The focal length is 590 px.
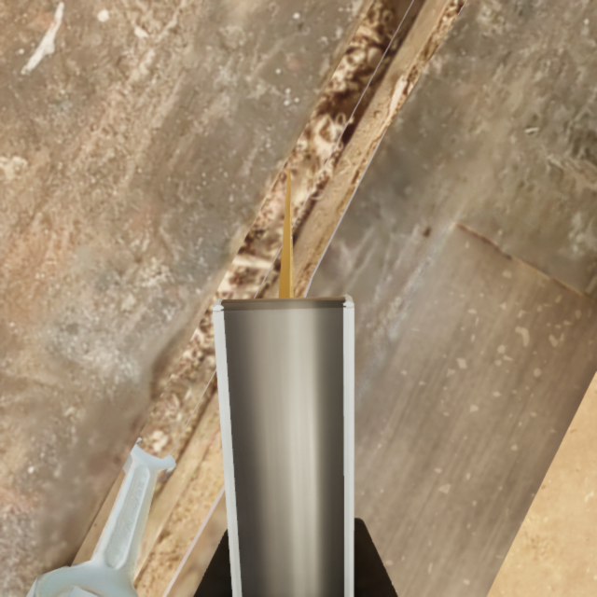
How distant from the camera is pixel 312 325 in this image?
5.8 cm

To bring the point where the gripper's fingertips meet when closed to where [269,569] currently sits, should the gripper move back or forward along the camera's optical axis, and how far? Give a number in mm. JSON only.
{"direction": "back", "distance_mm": 34}

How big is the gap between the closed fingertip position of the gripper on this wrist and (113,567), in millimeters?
219

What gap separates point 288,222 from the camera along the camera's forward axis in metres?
0.110

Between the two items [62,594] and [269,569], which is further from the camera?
[62,594]

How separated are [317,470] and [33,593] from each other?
227 mm

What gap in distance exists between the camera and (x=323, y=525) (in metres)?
0.064

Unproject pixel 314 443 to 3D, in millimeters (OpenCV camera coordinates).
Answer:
(2, 15, 61)

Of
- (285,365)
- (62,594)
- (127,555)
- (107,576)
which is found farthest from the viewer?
(127,555)

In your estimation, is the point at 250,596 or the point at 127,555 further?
the point at 127,555

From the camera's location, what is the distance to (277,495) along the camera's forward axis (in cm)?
6.3

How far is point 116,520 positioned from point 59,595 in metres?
0.083

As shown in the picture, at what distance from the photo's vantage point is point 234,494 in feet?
0.206

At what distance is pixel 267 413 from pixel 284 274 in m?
0.019

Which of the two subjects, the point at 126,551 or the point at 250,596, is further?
the point at 126,551

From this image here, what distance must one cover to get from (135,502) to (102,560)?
0.077 metres

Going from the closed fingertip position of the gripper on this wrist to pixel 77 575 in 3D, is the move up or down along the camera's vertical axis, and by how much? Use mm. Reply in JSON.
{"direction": "down", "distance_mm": 81}

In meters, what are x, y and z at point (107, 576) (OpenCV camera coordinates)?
(-0.088, 0.128, 0.271)

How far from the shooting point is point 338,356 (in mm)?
59

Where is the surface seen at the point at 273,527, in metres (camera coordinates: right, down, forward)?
(-0.003, 0.025, 0.064)

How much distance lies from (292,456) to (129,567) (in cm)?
26.6

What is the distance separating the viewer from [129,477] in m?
0.387

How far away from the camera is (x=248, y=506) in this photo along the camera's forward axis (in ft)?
0.208

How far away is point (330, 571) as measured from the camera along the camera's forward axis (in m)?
0.066

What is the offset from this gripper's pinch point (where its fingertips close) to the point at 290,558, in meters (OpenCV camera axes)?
(0.000, -0.013, -0.034)

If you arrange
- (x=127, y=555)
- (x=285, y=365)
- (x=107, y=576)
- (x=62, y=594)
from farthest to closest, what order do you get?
(x=127, y=555), (x=107, y=576), (x=62, y=594), (x=285, y=365)
